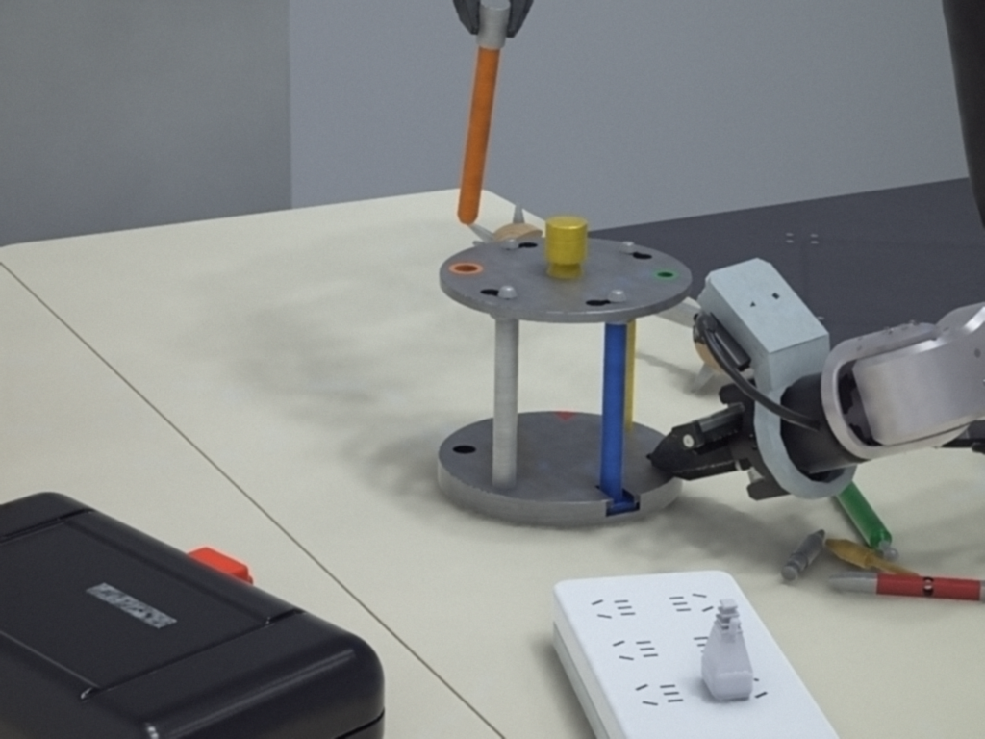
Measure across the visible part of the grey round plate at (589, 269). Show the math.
Physical size ≈ 13.3 cm
Edge pixels: (439, 269), (688, 269)
Apparent size = 688 − 439 = 249 px
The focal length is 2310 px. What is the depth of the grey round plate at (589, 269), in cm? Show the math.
Distance from the camera = focal length × physical size / apparent size = 2310 × 13.3 / 249 = 123.4 cm
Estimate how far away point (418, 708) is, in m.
1.020
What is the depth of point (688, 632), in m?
1.026
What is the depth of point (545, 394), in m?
1.396
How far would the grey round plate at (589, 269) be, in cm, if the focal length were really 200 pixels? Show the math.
Distance from the camera = focal length × physical size / apparent size = 200 × 13.3 / 249 = 10.7 cm
